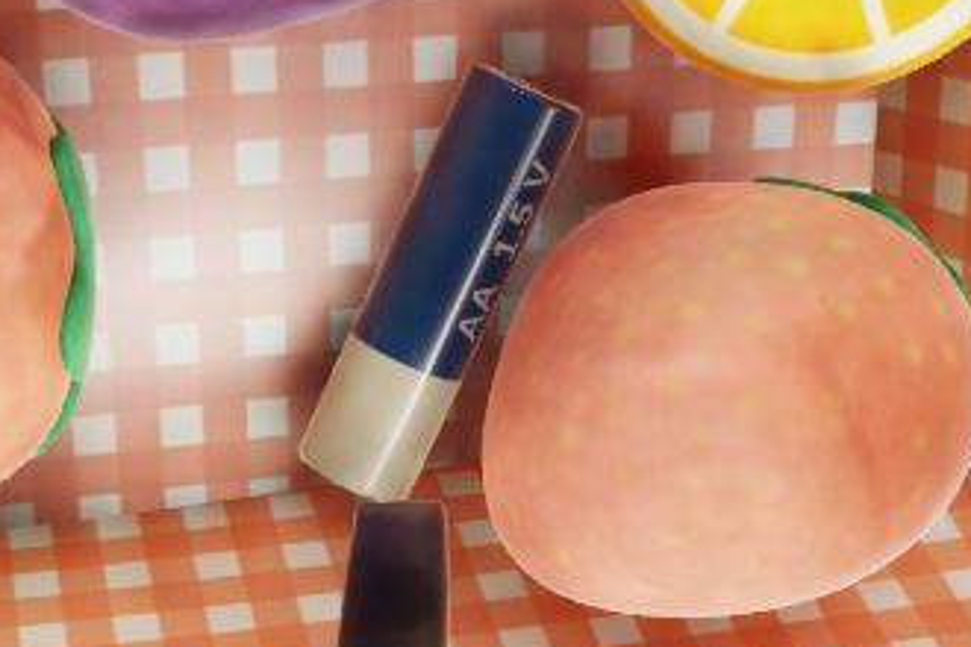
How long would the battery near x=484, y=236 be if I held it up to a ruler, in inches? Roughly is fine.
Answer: 2 inches
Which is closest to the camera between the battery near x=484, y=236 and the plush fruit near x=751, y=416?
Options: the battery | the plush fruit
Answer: the plush fruit
